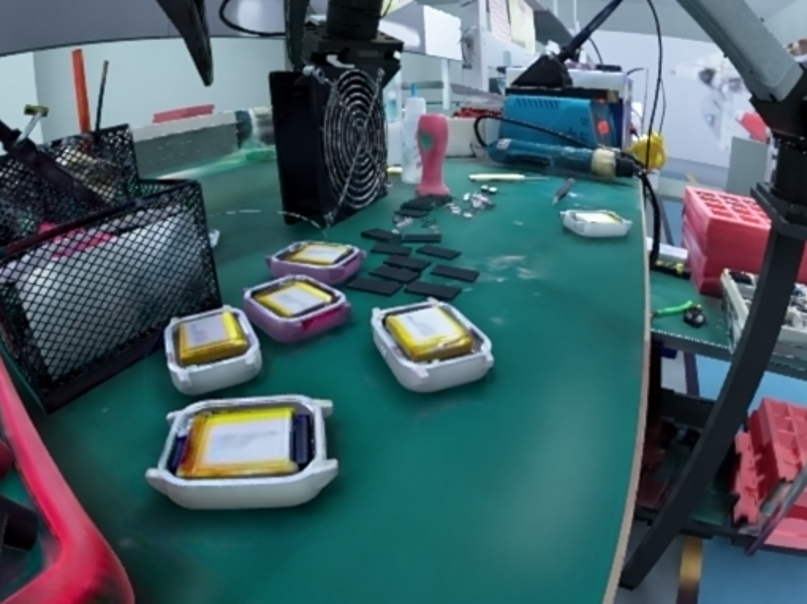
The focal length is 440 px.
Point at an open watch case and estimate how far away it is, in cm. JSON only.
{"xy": [276, 307], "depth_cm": 18.6}
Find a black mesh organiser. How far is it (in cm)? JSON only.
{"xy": [119, 315], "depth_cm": 16.1}
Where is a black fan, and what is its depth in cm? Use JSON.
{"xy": [340, 154], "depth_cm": 32.1}
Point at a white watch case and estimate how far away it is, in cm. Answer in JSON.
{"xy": [268, 454], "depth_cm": 10.8}
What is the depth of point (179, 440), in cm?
11.6
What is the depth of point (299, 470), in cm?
10.9
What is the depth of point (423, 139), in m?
0.389
